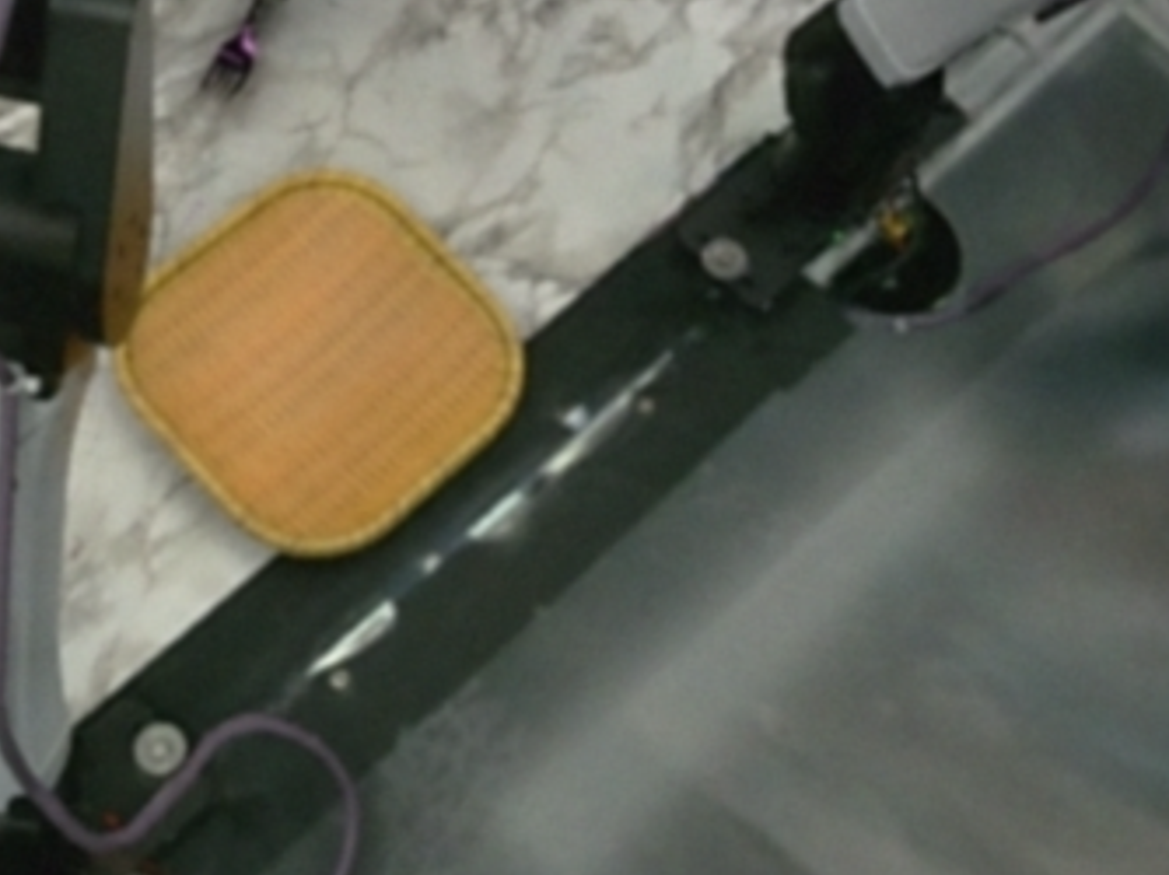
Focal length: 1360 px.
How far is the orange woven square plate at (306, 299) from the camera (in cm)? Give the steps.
Actual span ≈ 20.0 cm
Edges: (205, 231), (432, 489)
Span in the image = √((432 - 205)² + (489 - 231)²) = 344 px
Distance = focal length × actual span / span in the image = 1360 × 20.0 / 344 = 79.1 cm
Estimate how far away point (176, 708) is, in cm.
73.0
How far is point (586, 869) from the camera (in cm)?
72.5
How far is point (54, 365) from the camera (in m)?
0.456
